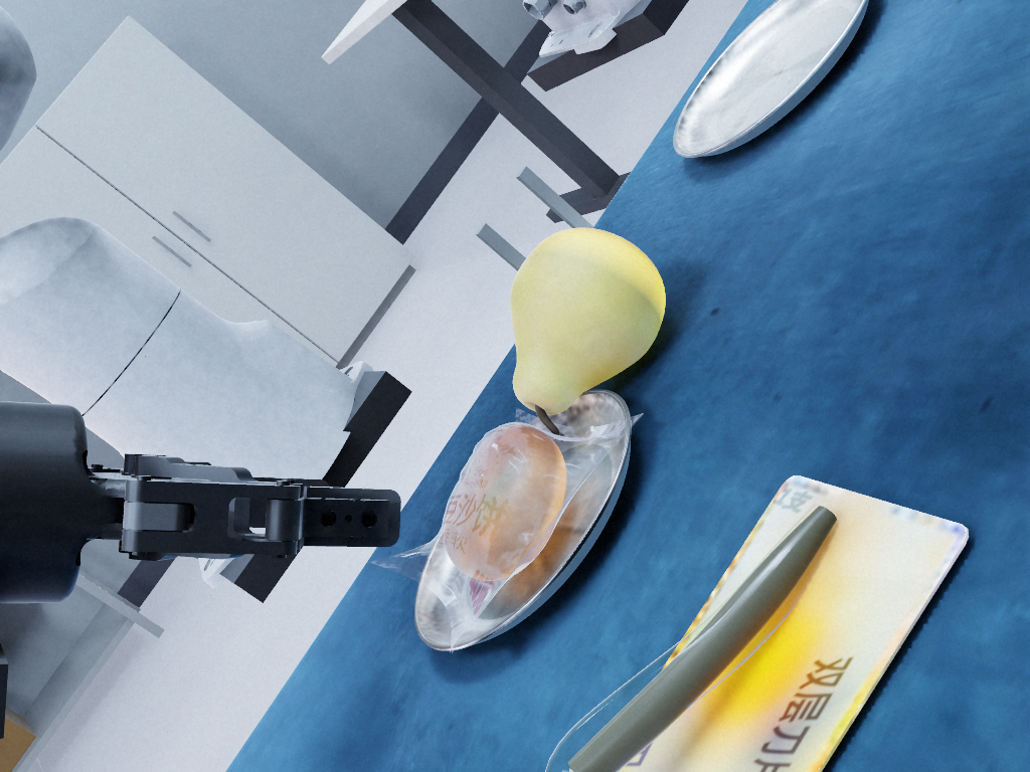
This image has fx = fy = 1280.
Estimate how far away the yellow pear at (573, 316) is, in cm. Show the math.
Real span: about 8.2 cm
Edge pixels: (513, 377), (640, 250)
Apparent span = sqrt((640 - 513)^2 + (377 - 250)^2) = 180 px
Depth = focal length * real span / apparent span = 1280 * 8.2 / 180 = 58.3 cm
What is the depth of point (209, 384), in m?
0.82
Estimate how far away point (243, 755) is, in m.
0.68
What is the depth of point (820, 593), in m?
0.39
